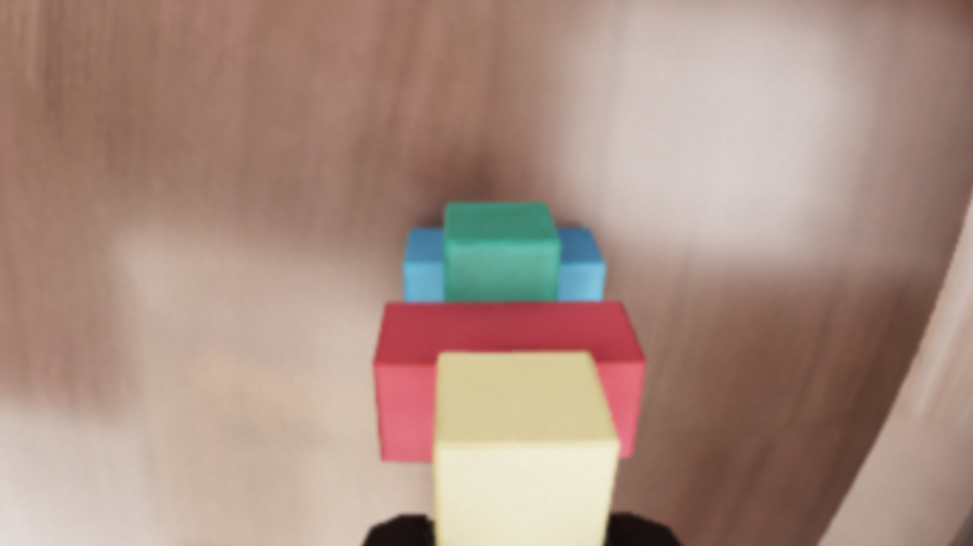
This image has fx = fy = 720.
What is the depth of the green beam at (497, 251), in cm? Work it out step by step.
Actual size ≈ 2.8 cm
Opposite edges: (444, 251), (559, 251)
Apparent size = 559 - 444 = 115 px
Depth = focal length · actual size / apparent size = 720 · 2.8 / 115 = 17.5 cm
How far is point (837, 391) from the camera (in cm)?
26.0
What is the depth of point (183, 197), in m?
0.232
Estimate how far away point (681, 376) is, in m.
0.257
